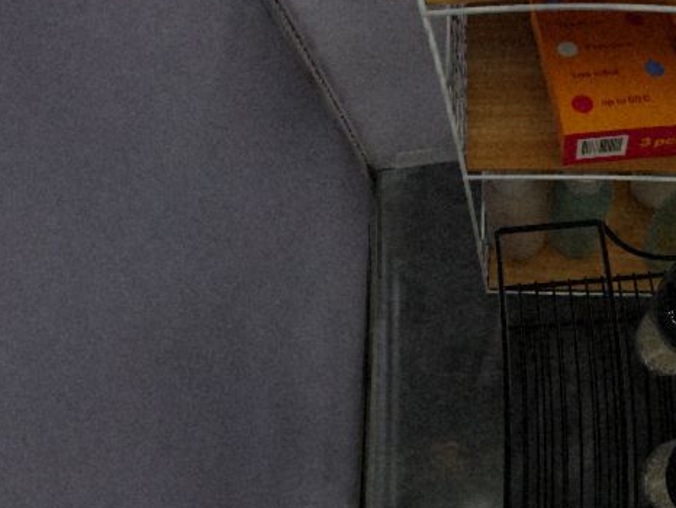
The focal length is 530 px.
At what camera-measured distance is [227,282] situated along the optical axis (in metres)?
0.363

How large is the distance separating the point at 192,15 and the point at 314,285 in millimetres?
280

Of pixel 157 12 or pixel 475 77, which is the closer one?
pixel 157 12

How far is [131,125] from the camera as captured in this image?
278 mm

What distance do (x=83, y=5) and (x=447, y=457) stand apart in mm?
530

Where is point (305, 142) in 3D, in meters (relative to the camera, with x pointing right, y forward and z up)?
(-0.033, 0.531, 0.114)

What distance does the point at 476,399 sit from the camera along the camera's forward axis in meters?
0.552

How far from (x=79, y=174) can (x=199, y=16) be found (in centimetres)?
18.2

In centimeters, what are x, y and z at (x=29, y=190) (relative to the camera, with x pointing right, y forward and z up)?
(-13.7, 20.6, 3.0)

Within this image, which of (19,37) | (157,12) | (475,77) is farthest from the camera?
(475,77)

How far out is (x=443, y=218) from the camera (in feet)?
2.161

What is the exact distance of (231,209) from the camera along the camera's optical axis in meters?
0.378

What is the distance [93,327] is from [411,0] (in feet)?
1.457

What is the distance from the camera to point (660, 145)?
0.327m

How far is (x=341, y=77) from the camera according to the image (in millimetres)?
614

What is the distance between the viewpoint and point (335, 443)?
0.535m

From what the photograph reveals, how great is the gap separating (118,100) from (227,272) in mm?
145

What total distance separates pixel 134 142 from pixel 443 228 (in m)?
0.449

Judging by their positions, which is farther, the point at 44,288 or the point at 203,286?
the point at 203,286

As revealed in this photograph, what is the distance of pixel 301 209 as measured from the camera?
0.504m

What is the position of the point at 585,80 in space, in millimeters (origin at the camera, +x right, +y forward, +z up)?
(181, 342, 128)

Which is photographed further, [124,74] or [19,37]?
[124,74]

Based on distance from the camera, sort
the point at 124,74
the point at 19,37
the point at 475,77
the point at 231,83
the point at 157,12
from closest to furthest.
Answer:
the point at 19,37, the point at 124,74, the point at 157,12, the point at 231,83, the point at 475,77
